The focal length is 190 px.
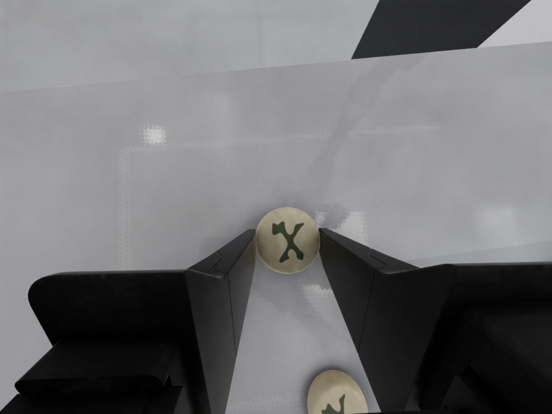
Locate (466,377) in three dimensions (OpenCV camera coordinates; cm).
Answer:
(3.6, 3.3, 3.7)

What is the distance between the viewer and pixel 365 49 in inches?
12.25

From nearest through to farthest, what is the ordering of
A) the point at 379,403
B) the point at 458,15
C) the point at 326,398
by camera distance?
the point at 379,403 < the point at 326,398 < the point at 458,15

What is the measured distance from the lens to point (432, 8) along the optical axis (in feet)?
0.769

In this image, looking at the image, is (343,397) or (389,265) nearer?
(389,265)

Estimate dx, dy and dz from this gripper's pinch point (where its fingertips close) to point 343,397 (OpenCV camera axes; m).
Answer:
(0.035, 0.098, 0.006)

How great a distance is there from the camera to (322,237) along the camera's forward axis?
10.1cm

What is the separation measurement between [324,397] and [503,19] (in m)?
0.410

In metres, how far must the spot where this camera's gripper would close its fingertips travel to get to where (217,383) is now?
0.069

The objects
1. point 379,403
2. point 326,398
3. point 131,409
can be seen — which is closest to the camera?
point 131,409

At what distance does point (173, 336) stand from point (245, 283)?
0.138ft

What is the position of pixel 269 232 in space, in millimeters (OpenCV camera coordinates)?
(-3, 14, 102)

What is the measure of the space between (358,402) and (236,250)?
0.418ft

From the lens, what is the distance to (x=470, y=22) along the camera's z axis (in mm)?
230

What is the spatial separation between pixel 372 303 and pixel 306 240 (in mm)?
46

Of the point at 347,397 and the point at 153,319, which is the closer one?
the point at 153,319

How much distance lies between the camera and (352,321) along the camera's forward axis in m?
0.073

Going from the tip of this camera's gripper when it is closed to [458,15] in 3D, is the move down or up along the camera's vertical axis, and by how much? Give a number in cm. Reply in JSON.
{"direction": "up", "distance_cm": 24.7}

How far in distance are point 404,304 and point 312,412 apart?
12.0cm

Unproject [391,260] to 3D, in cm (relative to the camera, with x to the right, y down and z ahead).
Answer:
(3.9, 1.8, 6.6)

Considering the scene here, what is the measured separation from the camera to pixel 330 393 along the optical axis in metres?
0.116

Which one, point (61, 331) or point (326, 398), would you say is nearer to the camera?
point (61, 331)

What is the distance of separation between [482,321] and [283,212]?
7.8 centimetres

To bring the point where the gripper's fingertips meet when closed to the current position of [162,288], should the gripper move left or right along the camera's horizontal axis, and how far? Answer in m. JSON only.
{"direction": "left", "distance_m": 0.026}

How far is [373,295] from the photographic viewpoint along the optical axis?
0.060 metres

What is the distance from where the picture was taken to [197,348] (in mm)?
40
